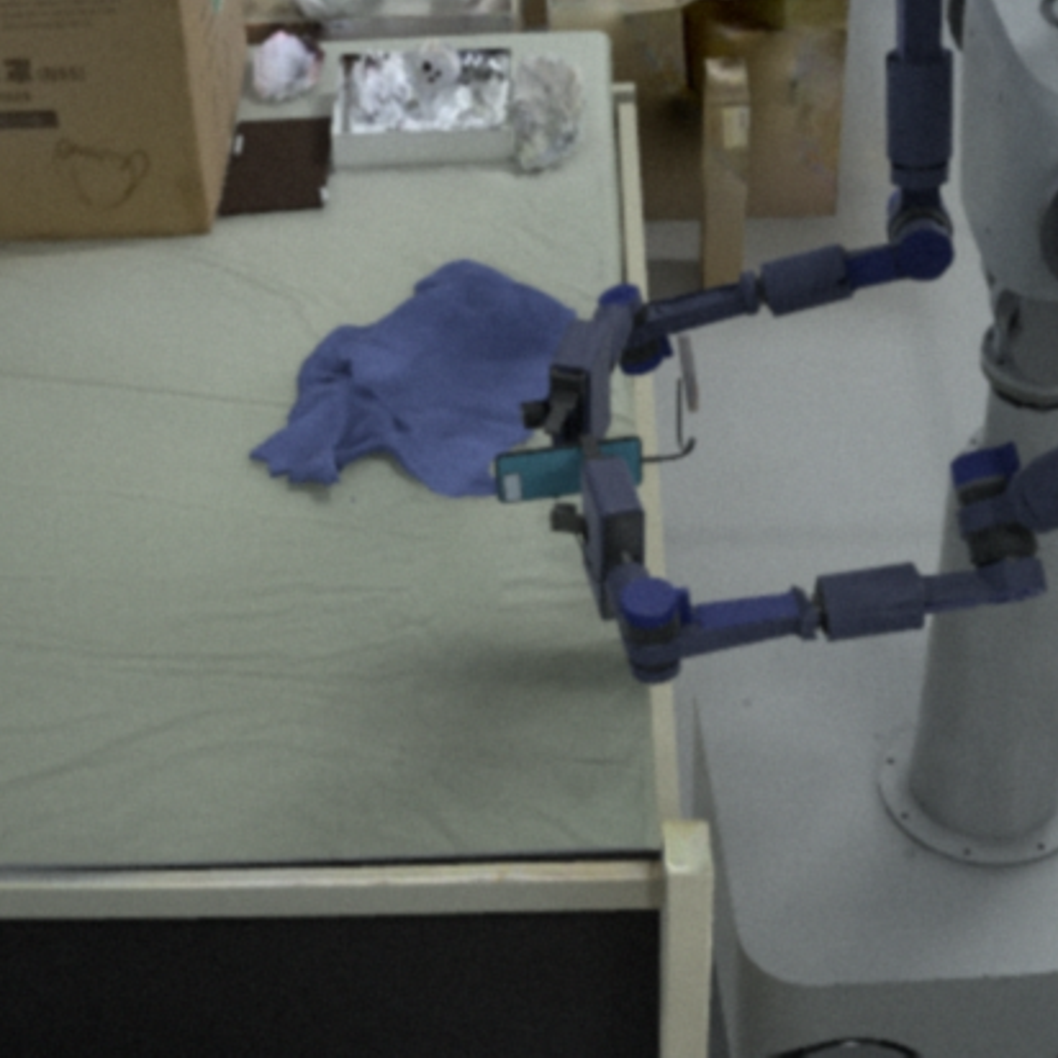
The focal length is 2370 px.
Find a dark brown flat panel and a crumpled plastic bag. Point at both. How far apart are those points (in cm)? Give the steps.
Dark brown flat panel: pixel (286, 168), depth ≈ 368.0 cm
Crumpled plastic bag: pixel (550, 132), depth ≈ 362.2 cm
Offset in the image plane ≈ 40.9 cm
Depth offset = 368.0 - 362.2 = 5.8 cm
Straight-line distance = √(offset in the image plane² + depth offset²) = √(40.9² + 5.8²) = 41.3 cm
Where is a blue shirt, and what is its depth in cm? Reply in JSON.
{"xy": [478, 335], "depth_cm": 329.7}
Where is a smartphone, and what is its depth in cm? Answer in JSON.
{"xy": [558, 466], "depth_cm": 251.3}
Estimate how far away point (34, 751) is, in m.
2.790
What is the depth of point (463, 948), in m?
2.284
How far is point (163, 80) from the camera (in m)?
3.417
